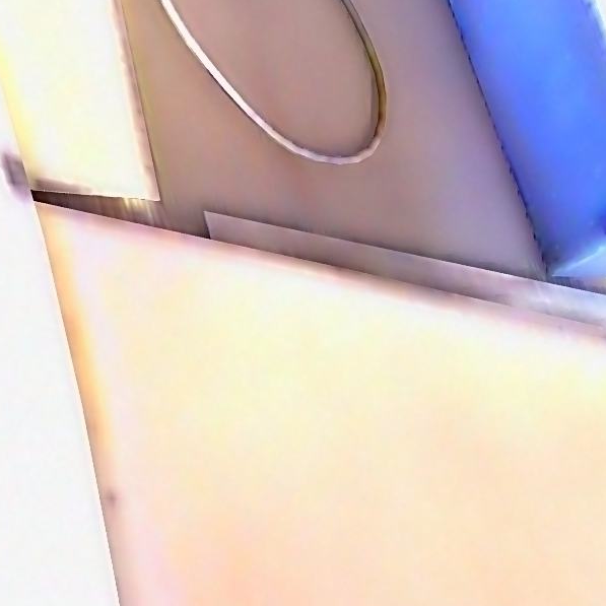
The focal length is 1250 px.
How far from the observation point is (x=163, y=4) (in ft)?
0.788

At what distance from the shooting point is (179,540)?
0.615 ft

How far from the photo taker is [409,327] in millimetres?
245

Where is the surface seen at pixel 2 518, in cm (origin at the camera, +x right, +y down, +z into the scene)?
(-4.1, 2.9, 16.5)

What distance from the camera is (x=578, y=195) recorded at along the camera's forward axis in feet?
0.947

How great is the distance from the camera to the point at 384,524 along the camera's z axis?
21.8 cm

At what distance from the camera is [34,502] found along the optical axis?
169 millimetres

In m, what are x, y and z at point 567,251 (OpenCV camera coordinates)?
(0.060, -0.011, 0.290)

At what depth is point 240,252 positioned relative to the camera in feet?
0.728

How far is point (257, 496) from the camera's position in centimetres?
20.2

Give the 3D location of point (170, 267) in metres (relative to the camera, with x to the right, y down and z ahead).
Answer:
(-0.022, -0.006, 0.209)

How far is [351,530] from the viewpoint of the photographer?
0.697 ft
